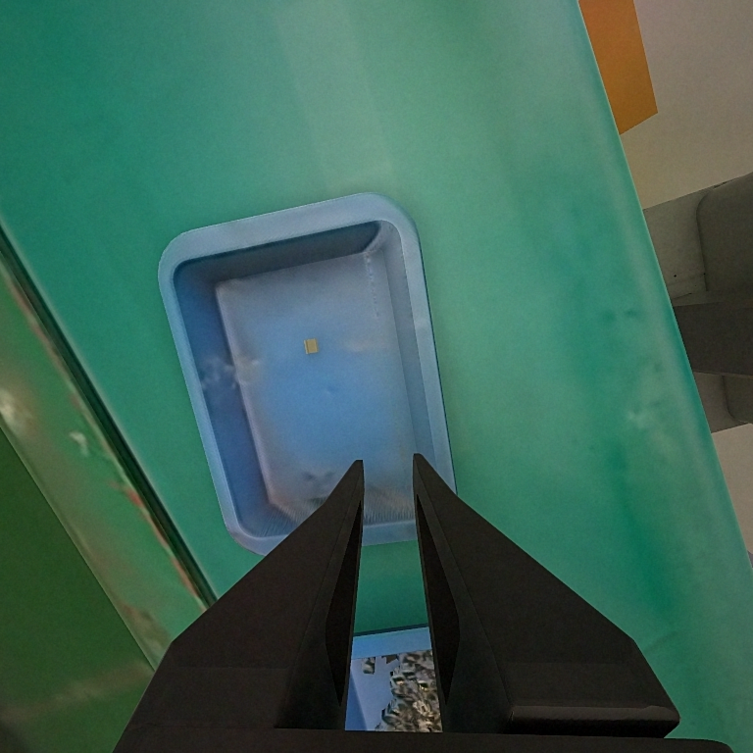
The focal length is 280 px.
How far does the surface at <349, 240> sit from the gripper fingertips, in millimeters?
approximately 100 millimeters
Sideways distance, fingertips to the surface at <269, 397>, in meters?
left by 0.063 meters
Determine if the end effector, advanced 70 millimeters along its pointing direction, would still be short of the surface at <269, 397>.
no
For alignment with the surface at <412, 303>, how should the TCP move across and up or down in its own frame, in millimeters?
right by 10 millimeters, up by 57 millimeters
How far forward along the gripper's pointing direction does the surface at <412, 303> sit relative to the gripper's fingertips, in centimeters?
approximately 3.8 centimeters
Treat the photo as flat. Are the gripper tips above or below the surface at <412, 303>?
below
